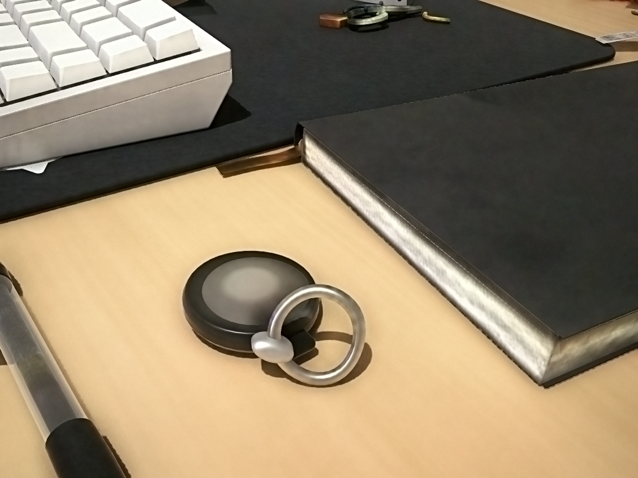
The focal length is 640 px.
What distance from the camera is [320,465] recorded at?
5.67 inches

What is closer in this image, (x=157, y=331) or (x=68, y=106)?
(x=157, y=331)

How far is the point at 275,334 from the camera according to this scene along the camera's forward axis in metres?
0.16

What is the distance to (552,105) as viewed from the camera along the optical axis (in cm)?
28.4

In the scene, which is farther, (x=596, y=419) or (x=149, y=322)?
(x=149, y=322)

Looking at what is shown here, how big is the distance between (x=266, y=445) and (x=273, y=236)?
8.5 centimetres

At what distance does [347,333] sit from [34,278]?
0.10 metres

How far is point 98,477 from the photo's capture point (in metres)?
0.13

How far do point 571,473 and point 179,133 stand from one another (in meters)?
0.20

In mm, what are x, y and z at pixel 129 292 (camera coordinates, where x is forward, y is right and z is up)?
(191, -56, -16)

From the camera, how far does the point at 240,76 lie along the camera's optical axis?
32.9 cm

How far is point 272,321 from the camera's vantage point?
6.31 inches

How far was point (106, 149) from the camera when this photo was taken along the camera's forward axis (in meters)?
0.26

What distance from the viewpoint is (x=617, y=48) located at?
1.354 ft

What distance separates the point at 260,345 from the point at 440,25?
1.074 feet

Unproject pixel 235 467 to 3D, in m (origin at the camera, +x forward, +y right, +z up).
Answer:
(0.143, -0.018, -0.051)

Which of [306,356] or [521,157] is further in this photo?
[521,157]

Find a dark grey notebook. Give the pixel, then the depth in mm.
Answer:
[536,219], 202 mm
